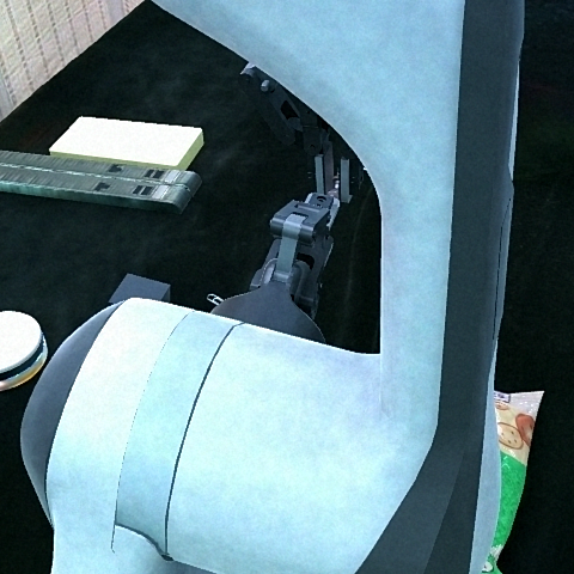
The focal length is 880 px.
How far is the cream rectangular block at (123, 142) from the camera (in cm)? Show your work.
Physical size ≈ 15.7 cm
Endpoints: (61, 136), (199, 150)
Size in pixels = √((199 - 61)² + (150 - 136)²) = 139 px
Depth = focal length × physical size / size in pixels = 880 × 15.7 / 139 = 99.4 cm
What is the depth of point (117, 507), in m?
0.315
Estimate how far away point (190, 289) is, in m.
0.793
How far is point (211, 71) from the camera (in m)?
1.135
